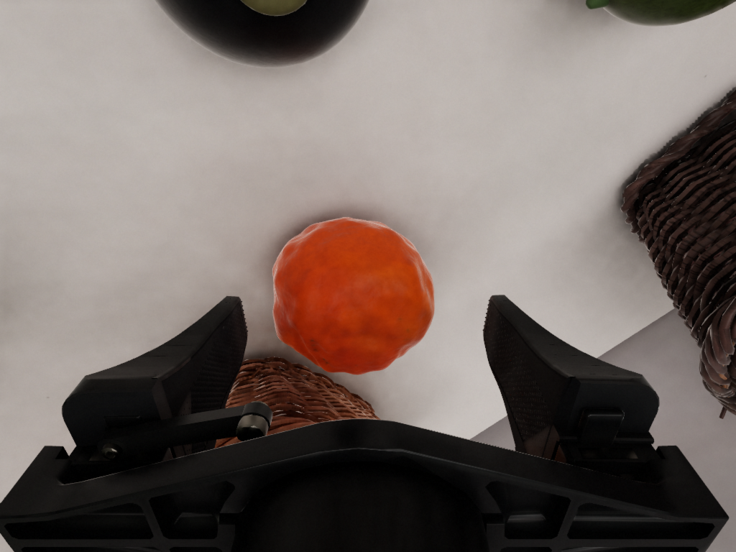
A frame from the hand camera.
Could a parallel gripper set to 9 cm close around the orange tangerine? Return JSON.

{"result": true}

